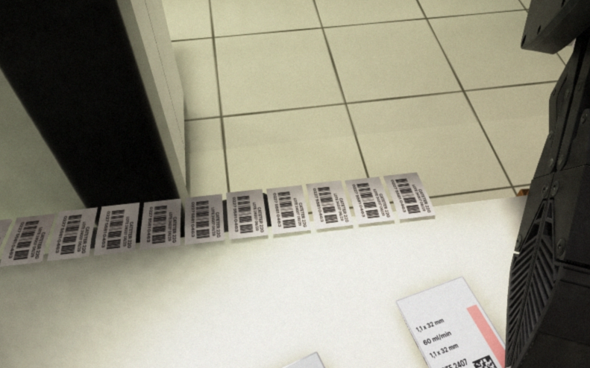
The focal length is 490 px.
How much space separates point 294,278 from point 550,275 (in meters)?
0.12

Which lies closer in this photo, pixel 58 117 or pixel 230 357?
pixel 230 357

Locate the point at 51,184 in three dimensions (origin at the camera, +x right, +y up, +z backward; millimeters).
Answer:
(-605, -1, -1231)

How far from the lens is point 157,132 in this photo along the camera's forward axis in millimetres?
705

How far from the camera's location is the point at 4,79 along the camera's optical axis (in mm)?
965

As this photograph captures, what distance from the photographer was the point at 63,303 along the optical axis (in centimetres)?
23.5

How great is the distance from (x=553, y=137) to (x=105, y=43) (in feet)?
1.69

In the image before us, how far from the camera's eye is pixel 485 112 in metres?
1.85

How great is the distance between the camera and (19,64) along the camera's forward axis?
0.56m

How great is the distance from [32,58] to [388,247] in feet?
1.61

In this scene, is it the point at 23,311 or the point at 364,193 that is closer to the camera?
the point at 23,311

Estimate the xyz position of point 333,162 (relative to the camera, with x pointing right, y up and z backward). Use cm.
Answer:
(13.1, 7.5, -169.8)

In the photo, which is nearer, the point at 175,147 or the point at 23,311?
the point at 23,311

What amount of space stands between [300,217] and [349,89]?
5.599ft

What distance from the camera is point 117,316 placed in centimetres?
23.2

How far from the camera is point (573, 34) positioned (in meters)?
0.18

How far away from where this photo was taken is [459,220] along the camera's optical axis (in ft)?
0.87
